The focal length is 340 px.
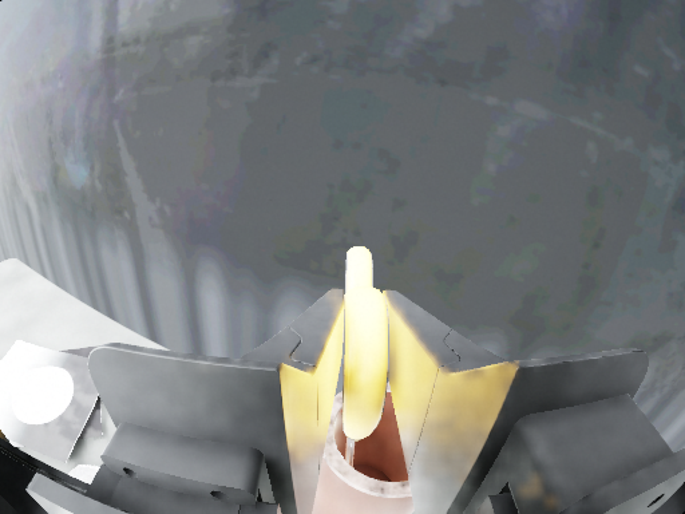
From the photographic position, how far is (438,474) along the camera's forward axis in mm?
54

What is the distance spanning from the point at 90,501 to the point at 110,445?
0.012 m

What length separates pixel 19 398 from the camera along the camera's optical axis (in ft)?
0.689

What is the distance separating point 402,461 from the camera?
21.8cm

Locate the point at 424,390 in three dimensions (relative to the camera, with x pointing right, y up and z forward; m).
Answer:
(0.017, -0.027, 0.065)

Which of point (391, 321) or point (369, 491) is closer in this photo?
point (391, 321)

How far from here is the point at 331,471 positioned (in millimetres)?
150

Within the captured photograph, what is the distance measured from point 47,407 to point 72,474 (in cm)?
8.1

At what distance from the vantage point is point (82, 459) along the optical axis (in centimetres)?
19.6

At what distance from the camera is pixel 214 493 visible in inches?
1.39

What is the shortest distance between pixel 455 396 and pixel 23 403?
1.289 ft

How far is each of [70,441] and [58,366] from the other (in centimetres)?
10.4

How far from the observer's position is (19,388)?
8.56 inches

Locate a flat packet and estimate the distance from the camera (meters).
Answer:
[92, 424], 0.227 meters

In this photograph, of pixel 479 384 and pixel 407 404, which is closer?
pixel 479 384

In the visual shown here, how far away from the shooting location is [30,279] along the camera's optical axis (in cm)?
38.3

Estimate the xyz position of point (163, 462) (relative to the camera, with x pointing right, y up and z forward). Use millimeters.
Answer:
(-24, -27, 35)

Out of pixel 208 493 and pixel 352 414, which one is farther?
pixel 352 414

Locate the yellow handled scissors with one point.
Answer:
[356, 367]
